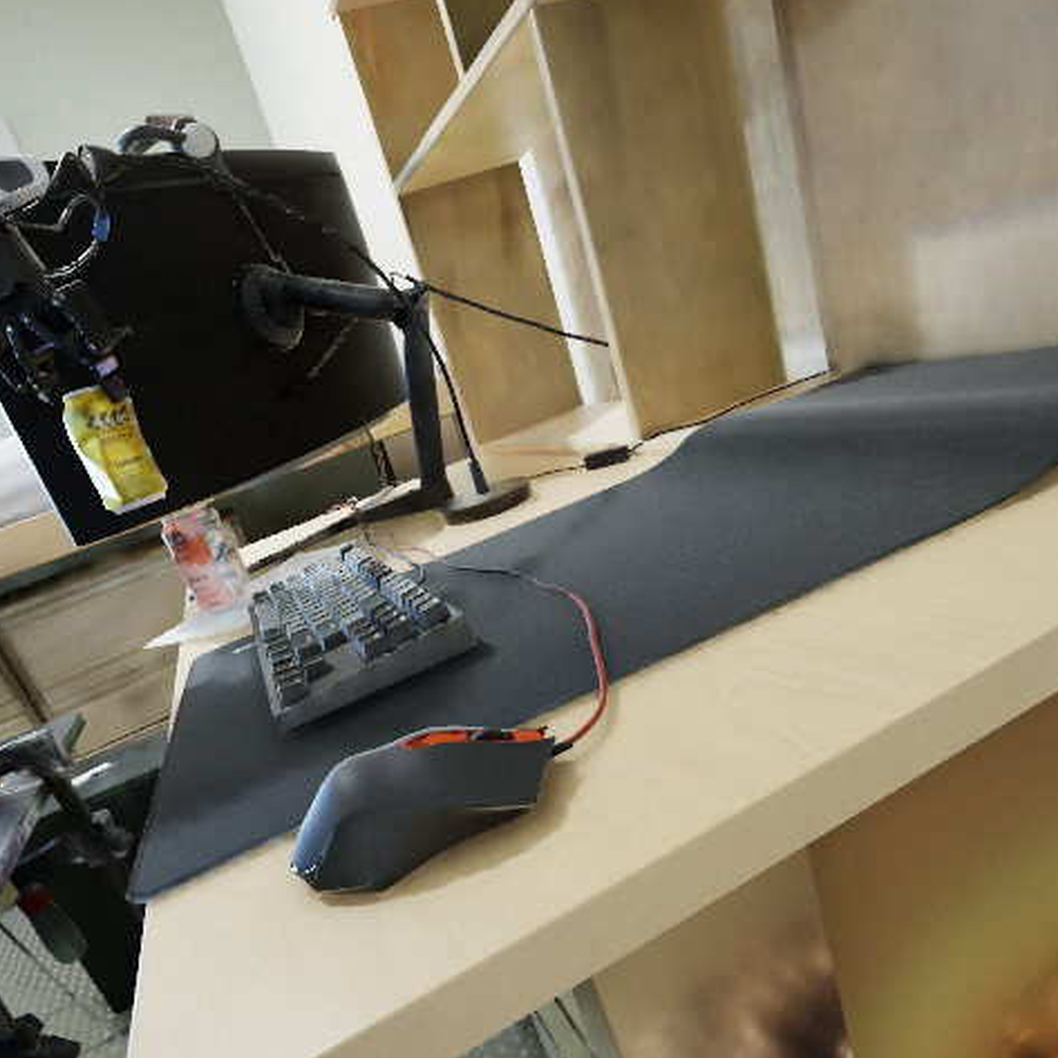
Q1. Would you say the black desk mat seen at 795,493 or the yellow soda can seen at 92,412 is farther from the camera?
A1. yellow soda can

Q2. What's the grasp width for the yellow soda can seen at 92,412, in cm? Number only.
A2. 6.4

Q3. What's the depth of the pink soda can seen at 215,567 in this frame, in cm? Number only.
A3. 84.1

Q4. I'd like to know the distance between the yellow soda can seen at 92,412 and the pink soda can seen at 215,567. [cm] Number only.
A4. 20.2

